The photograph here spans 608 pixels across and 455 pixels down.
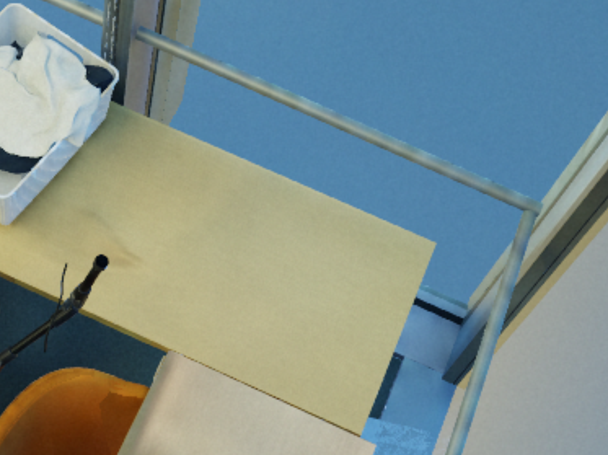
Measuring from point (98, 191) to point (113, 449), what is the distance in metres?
0.547

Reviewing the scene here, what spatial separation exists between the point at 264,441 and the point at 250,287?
1.048ft

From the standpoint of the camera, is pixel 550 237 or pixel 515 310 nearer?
pixel 550 237

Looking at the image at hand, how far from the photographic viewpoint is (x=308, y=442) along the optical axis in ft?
8.699

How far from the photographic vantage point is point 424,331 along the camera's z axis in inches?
141.21

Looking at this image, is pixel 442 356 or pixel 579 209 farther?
pixel 442 356

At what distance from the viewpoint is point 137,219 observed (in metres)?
2.787

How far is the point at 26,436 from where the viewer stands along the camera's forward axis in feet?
8.590

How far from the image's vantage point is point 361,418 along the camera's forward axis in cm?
269.2

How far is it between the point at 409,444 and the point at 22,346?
134.5 centimetres

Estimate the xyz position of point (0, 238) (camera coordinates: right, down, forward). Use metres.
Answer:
(-0.618, 0.024, 2.715)

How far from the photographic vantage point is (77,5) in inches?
109.24

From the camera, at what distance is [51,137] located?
2686 mm

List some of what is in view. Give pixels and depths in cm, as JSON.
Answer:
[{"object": "cream cloth", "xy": [13, 95], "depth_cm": 270.5}, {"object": "white plastic storage bin", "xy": [8, 199], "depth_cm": 260.0}]

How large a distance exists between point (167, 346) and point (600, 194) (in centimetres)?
88.5

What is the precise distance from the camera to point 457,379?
137.99 inches

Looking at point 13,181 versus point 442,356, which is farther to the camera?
point 442,356

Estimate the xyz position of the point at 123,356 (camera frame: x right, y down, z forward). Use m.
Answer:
(-0.463, 0.330, 3.442)
